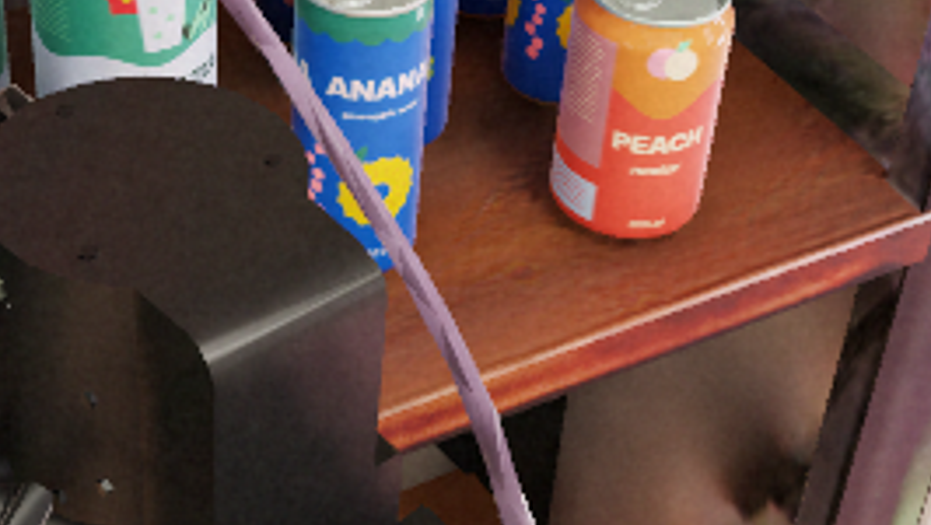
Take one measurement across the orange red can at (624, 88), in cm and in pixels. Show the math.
Real span ≈ 6.3 cm
Endpoints: (564, 77), (717, 106)
Span in the image = √((717 - 564)² + (106 - 77)²) = 156 px
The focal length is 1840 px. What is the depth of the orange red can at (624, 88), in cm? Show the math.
Distance from the camera = focal length · real span / span in the image = 1840 · 6.3 / 156 = 74.3 cm
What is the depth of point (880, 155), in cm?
86.2
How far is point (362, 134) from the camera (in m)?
0.700
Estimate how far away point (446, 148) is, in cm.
82.5
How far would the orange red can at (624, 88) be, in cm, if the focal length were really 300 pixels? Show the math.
Distance from the camera = focal length · real span / span in the image = 300 · 6.3 / 156 = 12.1 cm
